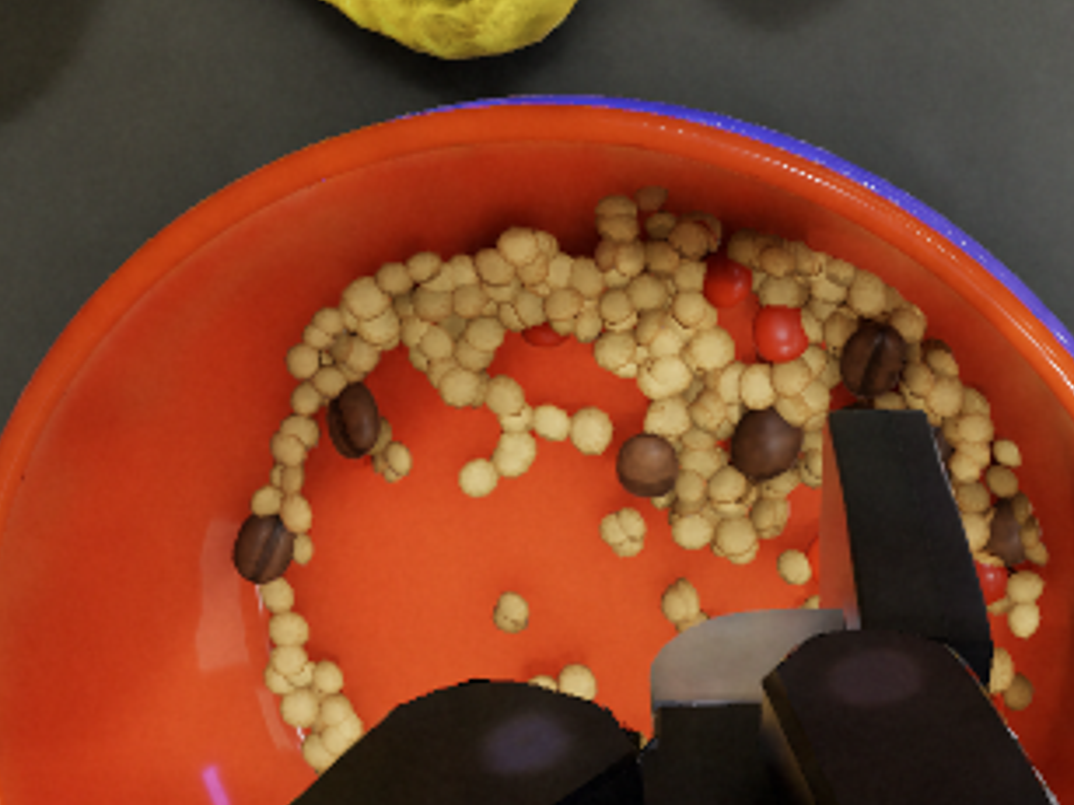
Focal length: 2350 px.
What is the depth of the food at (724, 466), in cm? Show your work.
Real span ≈ 2.2 cm
Edges: (651, 399), (786, 522)
Span in the image = sqrt((786 - 651)^2 + (522 - 399)^2) = 183 px
Depth = focal length * real span / span in the image = 2350 * 2.2 / 183 = 28.3 cm
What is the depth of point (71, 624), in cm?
28.0
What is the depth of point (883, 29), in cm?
29.2
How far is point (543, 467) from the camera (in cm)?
29.5
